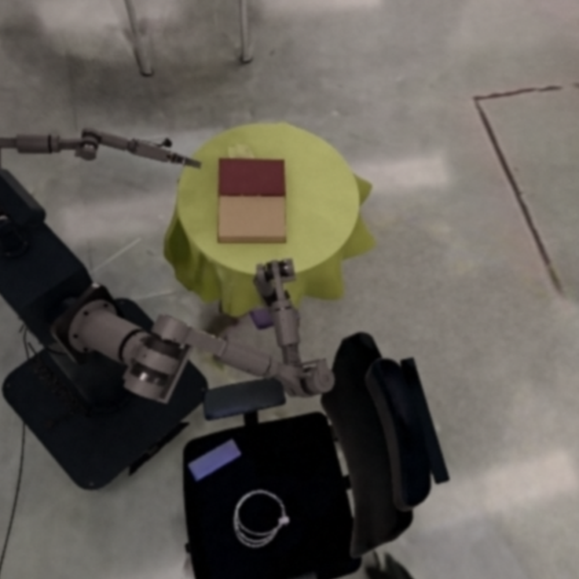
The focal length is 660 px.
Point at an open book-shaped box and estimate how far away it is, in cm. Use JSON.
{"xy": [245, 220], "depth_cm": 212.4}
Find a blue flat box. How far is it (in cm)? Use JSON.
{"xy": [200, 472], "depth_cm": 200.0}
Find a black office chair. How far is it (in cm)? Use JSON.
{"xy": [326, 531], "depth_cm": 199.7}
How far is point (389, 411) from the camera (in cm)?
149.6
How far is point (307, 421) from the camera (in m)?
2.14
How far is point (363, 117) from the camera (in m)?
3.38
